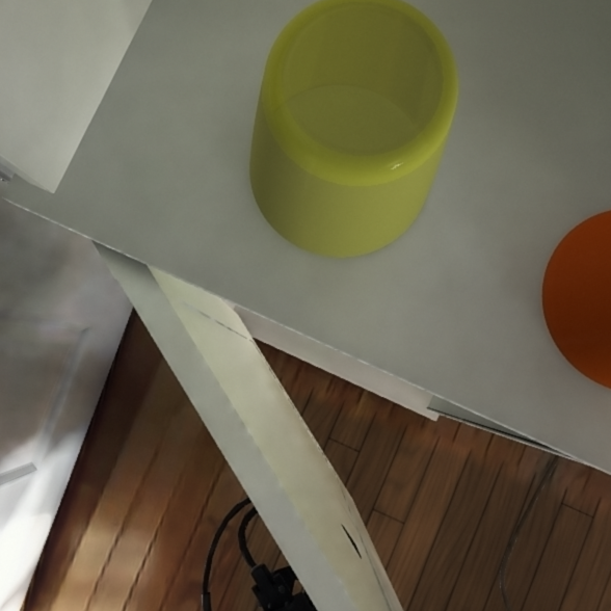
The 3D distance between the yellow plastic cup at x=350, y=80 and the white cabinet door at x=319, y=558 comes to 189 millimeters.
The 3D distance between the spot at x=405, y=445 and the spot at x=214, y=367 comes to 843 millimeters.
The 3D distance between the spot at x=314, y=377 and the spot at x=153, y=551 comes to 393 millimeters.
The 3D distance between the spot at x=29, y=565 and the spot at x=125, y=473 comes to 200 millimeters.
